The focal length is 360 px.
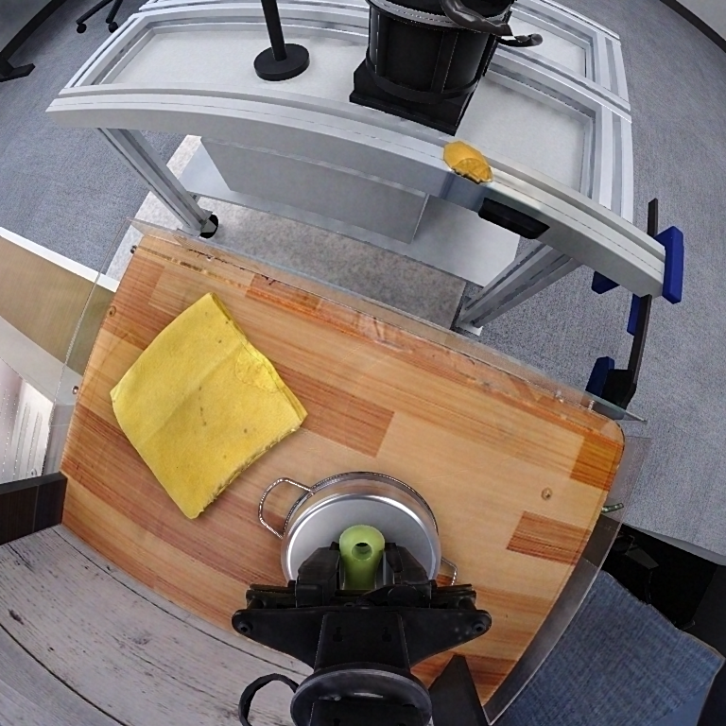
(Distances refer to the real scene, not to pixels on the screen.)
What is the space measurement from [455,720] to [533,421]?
0.698 ft

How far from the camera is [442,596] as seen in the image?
130 mm

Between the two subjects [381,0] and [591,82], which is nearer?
[381,0]

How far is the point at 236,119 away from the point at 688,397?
1.210m

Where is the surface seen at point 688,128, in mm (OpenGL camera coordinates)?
(1395, 1006, -868)

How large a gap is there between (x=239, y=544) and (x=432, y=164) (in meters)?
0.300

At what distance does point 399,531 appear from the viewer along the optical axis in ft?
0.605

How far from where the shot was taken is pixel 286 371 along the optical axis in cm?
22.4

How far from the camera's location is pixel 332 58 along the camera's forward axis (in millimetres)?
295

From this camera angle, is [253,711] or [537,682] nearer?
[253,711]

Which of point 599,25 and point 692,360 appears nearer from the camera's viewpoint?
point 599,25

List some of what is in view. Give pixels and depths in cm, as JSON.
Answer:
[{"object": "spatula", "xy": [358, 575], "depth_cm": 16.6}, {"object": "yellow towel", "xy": [225, 421], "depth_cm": 21.5}]

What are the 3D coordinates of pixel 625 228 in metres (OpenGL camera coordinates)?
(0.220, 0.113, -0.236)

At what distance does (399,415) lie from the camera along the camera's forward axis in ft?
0.727

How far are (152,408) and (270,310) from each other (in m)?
0.104

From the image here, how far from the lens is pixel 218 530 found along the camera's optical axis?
213 millimetres

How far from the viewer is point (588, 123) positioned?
281 mm

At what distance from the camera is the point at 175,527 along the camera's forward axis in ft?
0.697
